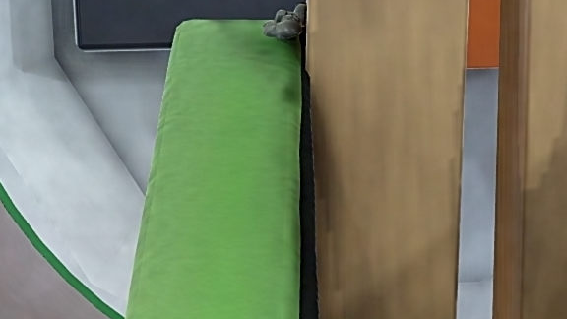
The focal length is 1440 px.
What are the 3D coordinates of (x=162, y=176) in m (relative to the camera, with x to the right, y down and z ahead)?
(-0.005, 0.001, 0.063)

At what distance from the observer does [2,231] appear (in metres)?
0.210

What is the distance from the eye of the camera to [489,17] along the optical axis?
150mm

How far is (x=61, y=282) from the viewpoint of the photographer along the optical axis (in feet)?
0.722

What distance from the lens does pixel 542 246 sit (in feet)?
0.235

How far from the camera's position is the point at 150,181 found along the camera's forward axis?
6.3 cm

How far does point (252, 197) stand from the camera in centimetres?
6.1

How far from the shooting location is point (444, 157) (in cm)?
7.1

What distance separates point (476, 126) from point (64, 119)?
0.168 feet

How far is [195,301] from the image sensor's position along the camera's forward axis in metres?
0.055

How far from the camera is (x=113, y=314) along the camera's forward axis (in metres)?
0.166

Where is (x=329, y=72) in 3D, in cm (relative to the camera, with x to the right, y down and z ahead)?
(0.2, -0.4, 7.1)

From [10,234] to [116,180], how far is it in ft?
0.132

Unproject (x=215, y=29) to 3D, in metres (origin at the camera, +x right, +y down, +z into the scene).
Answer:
(-0.004, -0.007, 0.074)
